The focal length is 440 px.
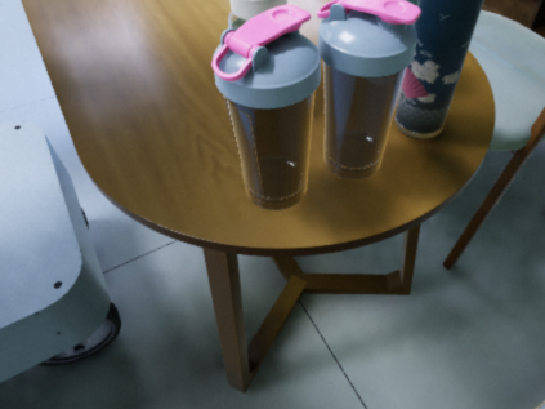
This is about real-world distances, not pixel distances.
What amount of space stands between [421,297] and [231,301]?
1.860 ft

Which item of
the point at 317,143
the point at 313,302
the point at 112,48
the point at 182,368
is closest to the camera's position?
the point at 317,143

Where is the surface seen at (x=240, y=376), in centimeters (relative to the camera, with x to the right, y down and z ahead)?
(-5.9, 33.9, 89.3)

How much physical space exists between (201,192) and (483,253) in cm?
89.7

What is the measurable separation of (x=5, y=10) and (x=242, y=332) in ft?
6.48

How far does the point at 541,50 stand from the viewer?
0.94 metres

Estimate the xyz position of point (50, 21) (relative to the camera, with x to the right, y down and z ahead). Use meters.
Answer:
(-0.364, -0.306, 0.771)

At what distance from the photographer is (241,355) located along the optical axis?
83.3cm

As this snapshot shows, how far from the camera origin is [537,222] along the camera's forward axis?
1171 mm

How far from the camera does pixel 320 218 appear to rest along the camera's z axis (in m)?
0.48

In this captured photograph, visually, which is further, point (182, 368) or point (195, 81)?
point (182, 368)

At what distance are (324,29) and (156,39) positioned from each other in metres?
0.41

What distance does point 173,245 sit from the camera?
1.20 metres

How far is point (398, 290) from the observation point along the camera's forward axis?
104.8 centimetres

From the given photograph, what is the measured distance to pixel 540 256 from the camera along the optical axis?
110.4 cm

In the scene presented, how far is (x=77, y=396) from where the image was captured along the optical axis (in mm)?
977

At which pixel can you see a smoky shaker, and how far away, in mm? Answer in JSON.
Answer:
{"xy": [285, 158], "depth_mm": 424}

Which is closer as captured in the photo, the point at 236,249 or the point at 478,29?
the point at 236,249
